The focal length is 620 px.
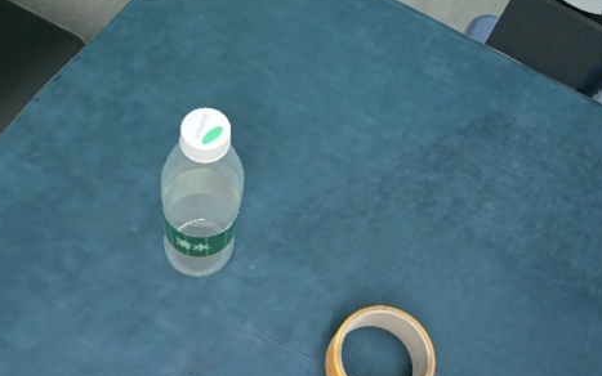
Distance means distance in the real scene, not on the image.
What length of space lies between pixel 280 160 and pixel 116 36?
9.50 inches

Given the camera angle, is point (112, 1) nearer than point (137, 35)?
No

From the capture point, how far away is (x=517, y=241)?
643mm

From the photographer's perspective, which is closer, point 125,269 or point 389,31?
point 125,269

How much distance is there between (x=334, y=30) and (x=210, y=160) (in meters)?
0.388

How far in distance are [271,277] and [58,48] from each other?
0.663 m

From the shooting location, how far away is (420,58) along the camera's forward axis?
740 mm

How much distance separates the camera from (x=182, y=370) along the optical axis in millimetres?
545

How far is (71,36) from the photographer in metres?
1.051

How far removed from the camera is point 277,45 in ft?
2.375

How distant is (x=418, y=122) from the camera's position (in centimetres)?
69.7

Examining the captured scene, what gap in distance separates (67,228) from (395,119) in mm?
367

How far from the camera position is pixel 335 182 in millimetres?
650

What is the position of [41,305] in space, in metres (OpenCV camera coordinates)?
(-0.237, 0.108, 0.556)

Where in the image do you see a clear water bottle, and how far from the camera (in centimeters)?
[192, 186], 43.2 centimeters

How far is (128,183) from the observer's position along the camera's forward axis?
0.622m

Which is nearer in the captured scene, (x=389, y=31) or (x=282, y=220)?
(x=282, y=220)

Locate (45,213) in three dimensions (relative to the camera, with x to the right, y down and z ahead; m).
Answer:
(-0.249, 0.025, 0.597)
